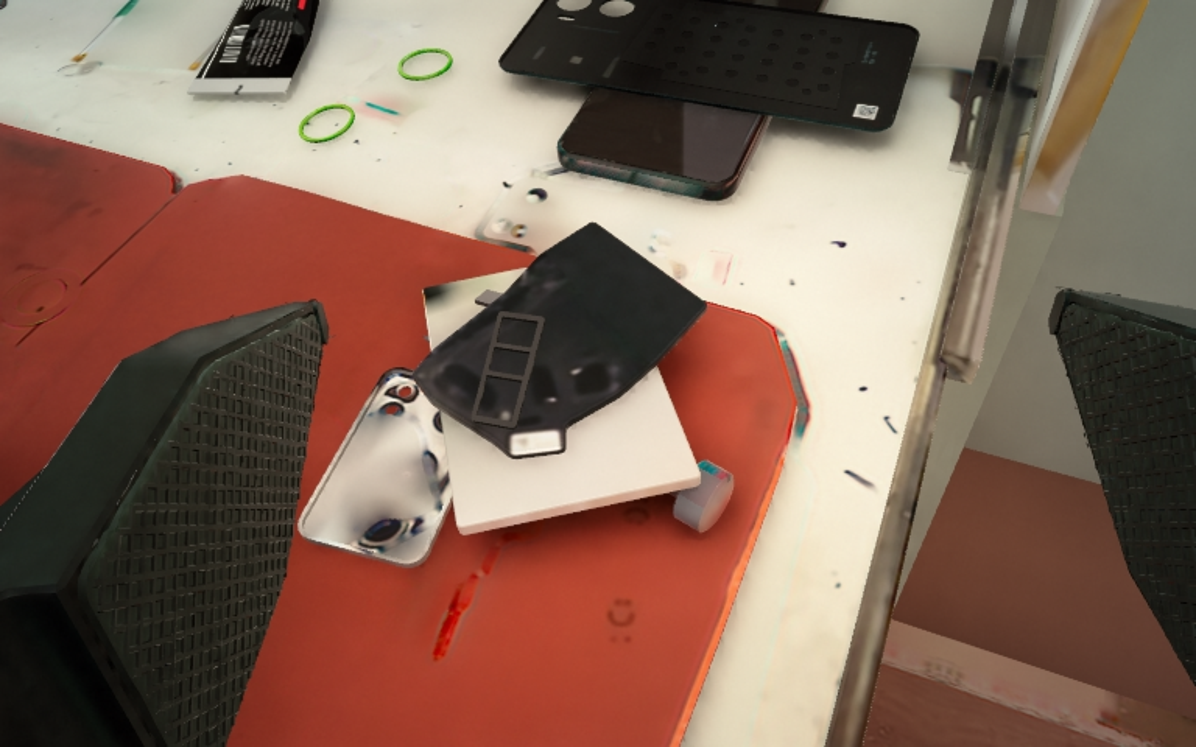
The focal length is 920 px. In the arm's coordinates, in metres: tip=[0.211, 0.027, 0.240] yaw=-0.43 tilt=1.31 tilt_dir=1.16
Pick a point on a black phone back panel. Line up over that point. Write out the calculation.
Black phone back panel: pixel (815, 63)
Spot straight below the gripper: (677, 715)
Gap right in the image ≈ 0.067 m
Gap up in the image ≈ 0.256 m
Image right, in the arm's axes = (cos(yaw), sin(yaw)) = (cos(-0.43), sin(-0.43)) = (0.909, -0.417)
Image up, in the arm's axes = (-sin(yaw), cos(yaw)) = (0.417, 0.909)
Move = gap right × image right + gap up × image up = 0.067 × (0.909, -0.417) + 0.256 × (0.417, 0.909) = (0.168, 0.205) m
Goal = tip + move = (0.211, 0.027) + (0.168, 0.205) = (0.379, 0.232) m
Distance to move = √(0.168² + 0.205²) = 0.265 m
Lined up already (within 0.02 m)? 0.265 ≥ 0.02, so no
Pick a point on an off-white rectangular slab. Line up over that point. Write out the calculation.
Off-white rectangular slab: pixel (642, 441)
Spot straight below the gripper: (677, 715)
Gap right in the image ≈ -0.005 m
Gap up in the image ≈ 0.065 m
Image right, in the arm's axes = (cos(yaw), sin(yaw)) = (cos(-0.43), sin(-0.43)) = (0.909, -0.417)
Image up, in the arm's axes = (-sin(yaw), cos(yaw)) = (0.417, 0.909)
Move = gap right × image right + gap up × image up = -0.005 × (0.909, -0.417) + 0.065 × (0.417, 0.909) = (0.023, 0.061) m
Goal = tip + move = (0.211, 0.027) + (0.023, 0.061) = (0.234, 0.088) m
Distance to move = √(0.023² + 0.061²) = 0.065 m
Lined up already (within 0.02 m)? 0.065 ≥ 0.02, so no
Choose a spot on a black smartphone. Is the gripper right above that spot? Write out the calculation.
Black smartphone: pixel (662, 136)
Spot straight below the gripper: (677, 715)
Gap right in the image ≈ 0.004 m
Gap up in the image ≈ 0.216 m
Image right, in the arm's axes = (cos(yaw), sin(yaw)) = (cos(-0.43), sin(-0.43)) = (0.909, -0.417)
Image up, in the arm's axes = (-sin(yaw), cos(yaw)) = (0.417, 0.909)
Move = gap right × image right + gap up × image up = 0.004 × (0.909, -0.417) + 0.216 × (0.417, 0.909) = (0.094, 0.195) m
Goal = tip + move = (0.211, 0.027) + (0.094, 0.195) = (0.305, 0.222) m
Distance to move = √(0.094² + 0.195²) = 0.216 m
Lined up (within 0.02 m)? 0.216 ≥ 0.02, so no
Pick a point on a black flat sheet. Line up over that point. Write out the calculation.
Black flat sheet: pixel (643, 316)
Spot straight below the gripper: (677, 715)
Gap right in the image ≈ -0.004 m
Gap up in the image ≈ 0.106 m
Image right, in the arm's axes = (cos(yaw), sin(yaw)) = (cos(-0.43), sin(-0.43)) = (0.909, -0.417)
Image up, in the arm's axes = (-sin(yaw), cos(yaw)) = (0.417, 0.909)
Move = gap right × image right + gap up × image up = -0.004 × (0.909, -0.417) + 0.106 × (0.417, 0.909) = (0.041, 0.098) m
Goal = tip + move = (0.211, 0.027) + (0.041, 0.098) = (0.252, 0.125) m
Distance to move = √(0.041² + 0.098²) = 0.106 m
Lined up already (within 0.02 m)? 0.106 ≥ 0.02, so no
